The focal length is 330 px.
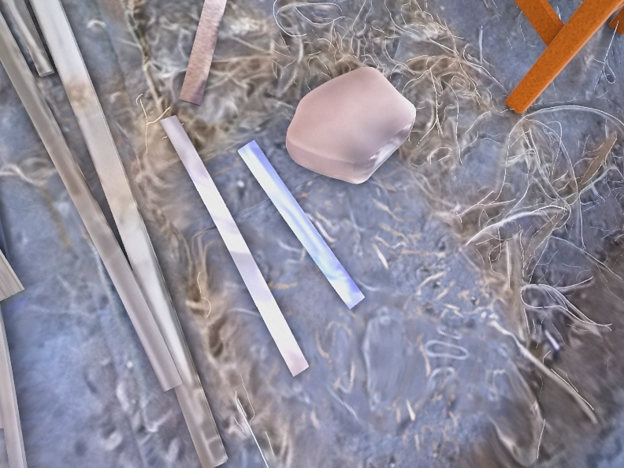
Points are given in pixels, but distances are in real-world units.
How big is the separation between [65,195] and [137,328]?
7.38 inches

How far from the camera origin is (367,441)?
0.46m

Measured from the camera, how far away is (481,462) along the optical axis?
0.46 meters

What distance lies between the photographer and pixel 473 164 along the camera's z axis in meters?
0.49

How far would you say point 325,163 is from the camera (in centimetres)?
41.3

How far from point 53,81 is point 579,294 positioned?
0.80 m

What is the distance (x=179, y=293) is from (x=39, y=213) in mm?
190

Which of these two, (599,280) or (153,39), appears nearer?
(153,39)

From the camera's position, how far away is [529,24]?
1.695 feet

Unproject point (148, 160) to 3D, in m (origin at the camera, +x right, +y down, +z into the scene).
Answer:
(-0.201, -0.093, 0.421)

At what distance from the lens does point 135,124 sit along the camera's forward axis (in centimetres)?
42.1

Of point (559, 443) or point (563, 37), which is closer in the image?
point (563, 37)

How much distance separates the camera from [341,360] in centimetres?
45.8

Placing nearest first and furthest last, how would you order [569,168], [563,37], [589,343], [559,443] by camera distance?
[563,37] < [559,443] < [589,343] < [569,168]

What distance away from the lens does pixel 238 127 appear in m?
0.44

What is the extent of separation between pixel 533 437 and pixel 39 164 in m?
0.73

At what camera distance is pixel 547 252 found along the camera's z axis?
1.650 feet

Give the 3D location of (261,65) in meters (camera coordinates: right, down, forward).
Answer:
(-0.066, -0.226, 0.437)

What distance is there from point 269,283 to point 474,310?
11.79 inches

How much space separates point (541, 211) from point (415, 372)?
0.32 meters

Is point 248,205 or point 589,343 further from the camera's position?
point 589,343

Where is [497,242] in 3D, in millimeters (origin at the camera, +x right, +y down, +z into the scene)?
(283, 12, 484)

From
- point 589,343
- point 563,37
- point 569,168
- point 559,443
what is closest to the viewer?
point 563,37
